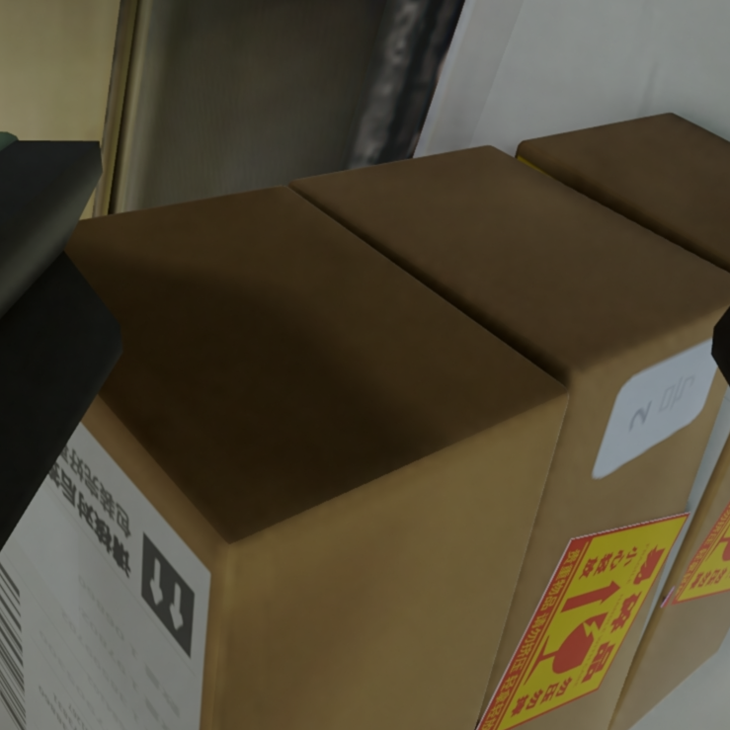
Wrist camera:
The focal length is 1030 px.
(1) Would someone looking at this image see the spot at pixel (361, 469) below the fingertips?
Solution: Yes
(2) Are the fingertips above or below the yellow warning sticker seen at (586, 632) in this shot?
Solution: Above
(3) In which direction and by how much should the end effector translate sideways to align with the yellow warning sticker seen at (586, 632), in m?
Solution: Right 0.034 metres
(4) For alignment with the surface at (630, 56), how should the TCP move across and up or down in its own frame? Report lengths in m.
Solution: Right 0.060 metres and down 0.018 metres
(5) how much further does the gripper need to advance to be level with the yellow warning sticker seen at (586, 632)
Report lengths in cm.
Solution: Approximately 7.6 centimetres
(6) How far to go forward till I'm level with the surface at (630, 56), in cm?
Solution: Approximately 19.7 centimetres
